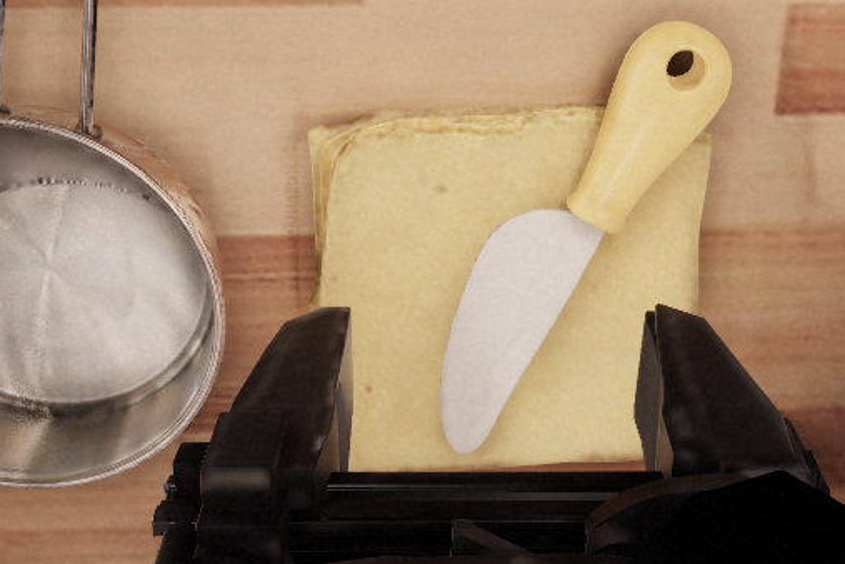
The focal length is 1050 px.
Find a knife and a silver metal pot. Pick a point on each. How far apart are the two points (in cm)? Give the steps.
Knife: pixel (509, 266), depth ~ 28.0 cm
Silver metal pot: pixel (97, 276), depth ~ 28.4 cm
Offset across the image ~ 11.1 cm
Depth offset = 28.4 - 28.0 = 0.4 cm
Distance = sqrt(offset across the image**2 + depth offset**2) = sqrt(11.1**2 + 0.4**2) = 11.1 cm
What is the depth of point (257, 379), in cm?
16.8
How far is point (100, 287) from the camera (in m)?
0.285
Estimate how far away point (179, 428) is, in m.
0.270
